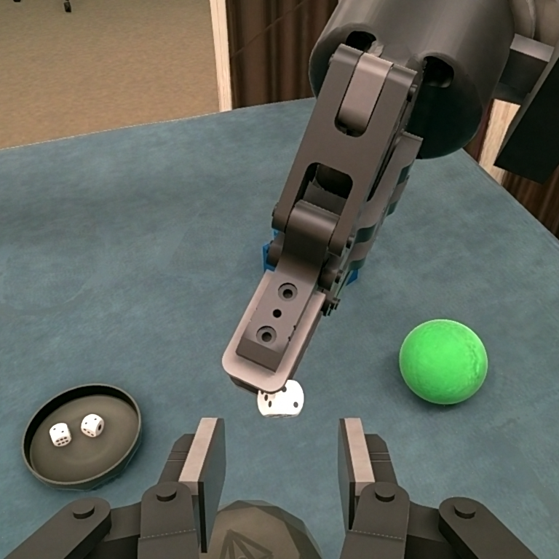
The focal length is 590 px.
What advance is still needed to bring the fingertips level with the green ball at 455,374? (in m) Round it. About 0.22 m along the axis.
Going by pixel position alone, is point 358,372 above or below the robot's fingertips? Point 358,372 appears above the robot's fingertips in the picture.
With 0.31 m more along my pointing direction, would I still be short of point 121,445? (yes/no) no
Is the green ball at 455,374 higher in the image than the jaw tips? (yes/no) Yes.
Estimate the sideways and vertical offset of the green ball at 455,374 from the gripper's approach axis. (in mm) Shift 116 mm to the right and 74 mm down.
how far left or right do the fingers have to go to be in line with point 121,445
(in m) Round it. 0.12 m to the left, roughly.
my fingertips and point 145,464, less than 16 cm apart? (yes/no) no
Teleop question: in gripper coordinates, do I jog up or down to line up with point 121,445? In the gripper's own frame, the vertical direction toward point 121,445 is down.
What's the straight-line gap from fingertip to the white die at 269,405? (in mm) Approximately 16 mm.
